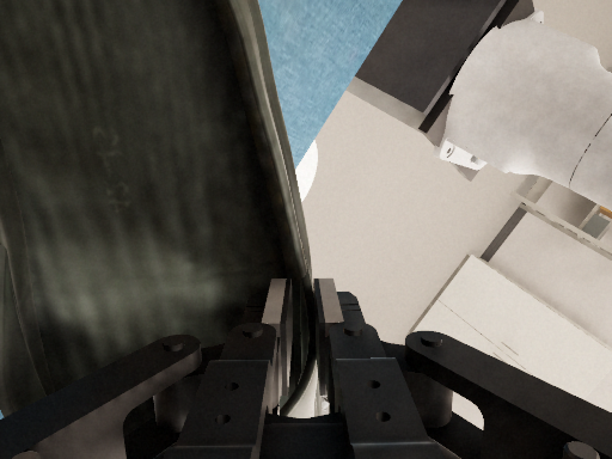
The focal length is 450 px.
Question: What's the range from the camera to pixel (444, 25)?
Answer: Around 0.474 meters.

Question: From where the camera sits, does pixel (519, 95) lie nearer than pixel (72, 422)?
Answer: No.

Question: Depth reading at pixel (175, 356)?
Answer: Around 0.101 meters.

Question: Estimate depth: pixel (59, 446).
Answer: Around 0.078 meters.

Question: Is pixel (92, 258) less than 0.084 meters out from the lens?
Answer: No.

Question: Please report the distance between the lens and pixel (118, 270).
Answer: Around 0.148 meters.

